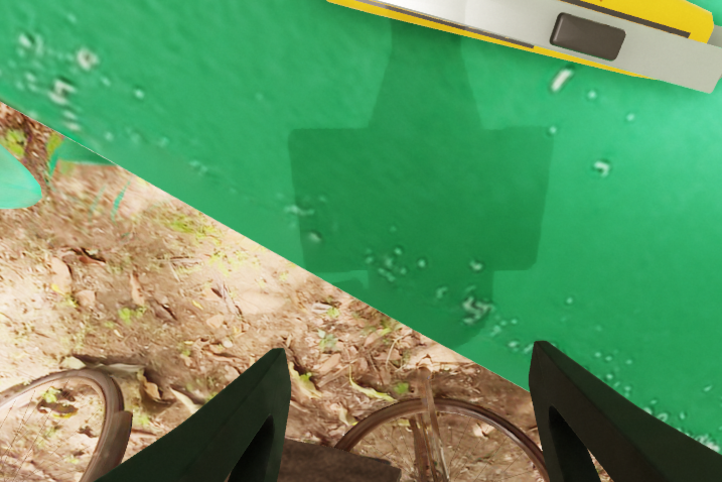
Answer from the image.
Query: In the wrist camera, up or down from the end effector centerline, how far is point 654,8, in m? Format: JSON Use signs: + is up.
Result: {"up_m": 0.077}
Query: What is the forward (approach-axis) distance from the jaw tips to point 654,8, in m? Format: JSON
Result: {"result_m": 0.077}
Query: Is point 654,8 positioned to the left or right of the gripper in this frame? Format: JSON
Result: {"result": "right"}
